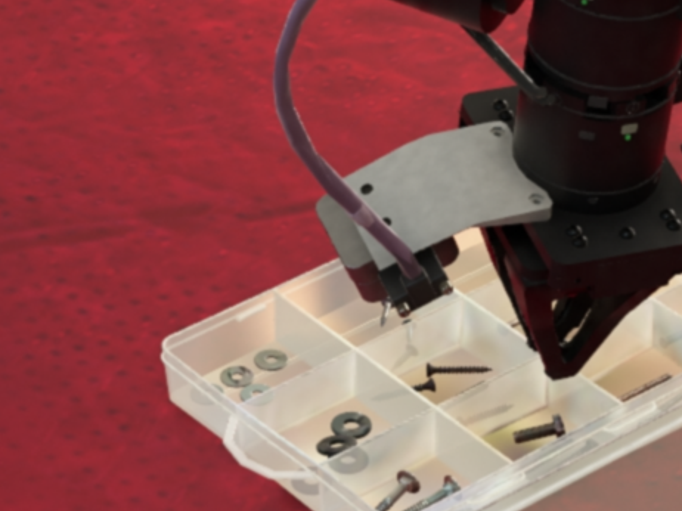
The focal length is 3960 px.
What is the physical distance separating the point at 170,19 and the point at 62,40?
5.3cm

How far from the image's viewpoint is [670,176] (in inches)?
58.75

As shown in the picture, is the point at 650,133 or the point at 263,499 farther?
the point at 263,499

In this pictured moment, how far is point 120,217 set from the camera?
1725 mm

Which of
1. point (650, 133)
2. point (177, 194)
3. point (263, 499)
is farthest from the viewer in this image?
point (177, 194)

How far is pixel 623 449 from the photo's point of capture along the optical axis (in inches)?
61.65

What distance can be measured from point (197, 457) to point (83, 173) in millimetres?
212

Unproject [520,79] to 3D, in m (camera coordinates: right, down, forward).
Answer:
(0.065, -0.064, 1.440)

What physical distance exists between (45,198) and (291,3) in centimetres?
19.6

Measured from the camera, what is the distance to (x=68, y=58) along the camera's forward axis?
6.011 feet

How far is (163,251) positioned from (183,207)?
0.04 m

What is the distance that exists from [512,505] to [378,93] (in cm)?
32.5

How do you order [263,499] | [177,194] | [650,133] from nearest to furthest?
[650,133] → [263,499] → [177,194]

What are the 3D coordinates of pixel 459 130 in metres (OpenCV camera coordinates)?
(0.045, -0.047, 1.496)

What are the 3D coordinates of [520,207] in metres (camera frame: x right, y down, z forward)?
(0.066, -0.018, 1.464)

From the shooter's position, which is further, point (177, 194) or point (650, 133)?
point (177, 194)

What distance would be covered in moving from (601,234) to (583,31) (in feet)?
0.28

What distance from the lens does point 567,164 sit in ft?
4.78

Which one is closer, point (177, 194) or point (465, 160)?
point (465, 160)

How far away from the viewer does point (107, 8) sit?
6.131ft

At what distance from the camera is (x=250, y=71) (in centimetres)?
182.3

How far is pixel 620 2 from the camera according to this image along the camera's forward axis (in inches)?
55.37

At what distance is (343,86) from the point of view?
181.2 cm
